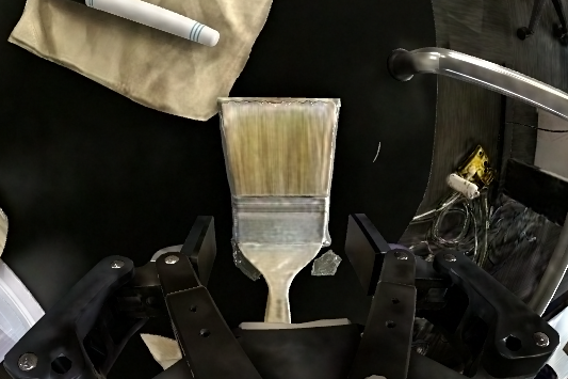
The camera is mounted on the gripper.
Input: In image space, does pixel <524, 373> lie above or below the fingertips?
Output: below
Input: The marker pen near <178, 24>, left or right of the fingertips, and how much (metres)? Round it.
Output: 0.05 left
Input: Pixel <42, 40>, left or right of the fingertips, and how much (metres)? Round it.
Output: 0.16 left
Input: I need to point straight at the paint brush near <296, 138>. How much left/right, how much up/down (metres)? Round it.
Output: 0.01 right; 0.05 up
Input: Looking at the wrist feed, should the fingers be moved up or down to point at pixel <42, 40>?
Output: up
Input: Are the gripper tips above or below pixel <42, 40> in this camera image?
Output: below
